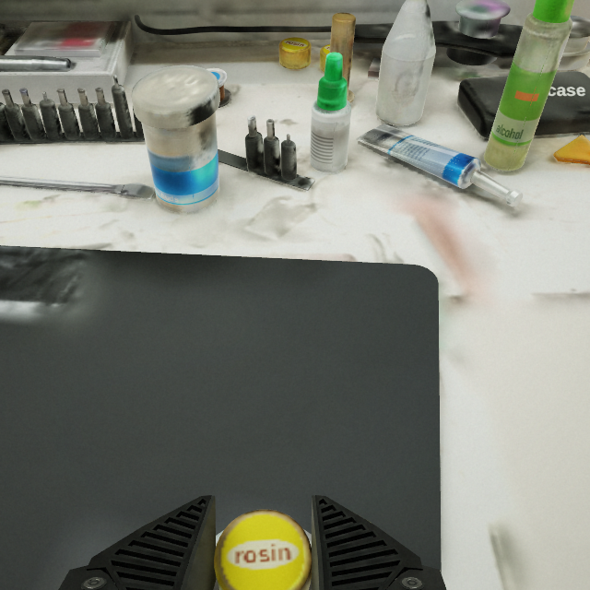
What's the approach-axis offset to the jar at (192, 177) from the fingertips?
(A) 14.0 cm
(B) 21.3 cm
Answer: B
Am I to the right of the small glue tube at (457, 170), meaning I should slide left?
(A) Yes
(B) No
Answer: B
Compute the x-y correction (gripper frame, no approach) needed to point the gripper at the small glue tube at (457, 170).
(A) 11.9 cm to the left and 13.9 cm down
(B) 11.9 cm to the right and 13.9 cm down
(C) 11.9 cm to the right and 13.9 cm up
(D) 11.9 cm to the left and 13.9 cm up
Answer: C
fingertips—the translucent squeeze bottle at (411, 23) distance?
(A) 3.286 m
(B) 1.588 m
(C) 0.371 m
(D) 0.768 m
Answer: C
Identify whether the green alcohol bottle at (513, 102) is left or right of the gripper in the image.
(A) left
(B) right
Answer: B
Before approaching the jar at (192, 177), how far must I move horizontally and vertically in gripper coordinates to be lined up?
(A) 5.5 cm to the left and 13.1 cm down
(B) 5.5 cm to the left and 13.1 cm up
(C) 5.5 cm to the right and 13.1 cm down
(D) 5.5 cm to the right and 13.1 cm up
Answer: B
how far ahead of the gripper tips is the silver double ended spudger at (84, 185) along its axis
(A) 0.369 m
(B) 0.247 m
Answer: B
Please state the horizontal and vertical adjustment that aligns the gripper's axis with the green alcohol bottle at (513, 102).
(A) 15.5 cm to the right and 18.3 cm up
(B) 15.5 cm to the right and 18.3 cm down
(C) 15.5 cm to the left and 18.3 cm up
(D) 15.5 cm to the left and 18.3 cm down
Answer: A
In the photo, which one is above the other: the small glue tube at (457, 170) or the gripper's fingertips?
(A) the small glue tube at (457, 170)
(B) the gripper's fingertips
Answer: A
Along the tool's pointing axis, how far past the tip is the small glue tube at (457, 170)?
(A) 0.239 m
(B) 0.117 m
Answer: A
